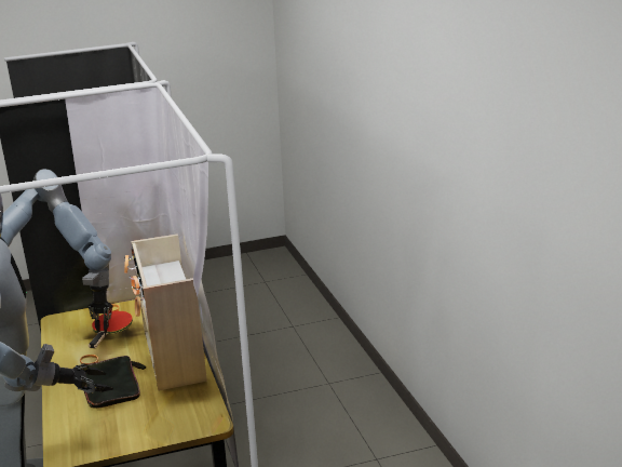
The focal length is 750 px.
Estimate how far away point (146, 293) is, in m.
2.45
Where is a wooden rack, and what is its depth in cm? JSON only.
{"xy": [162, 334], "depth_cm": 252.4}
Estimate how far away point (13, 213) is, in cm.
272.6
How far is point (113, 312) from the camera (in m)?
2.98
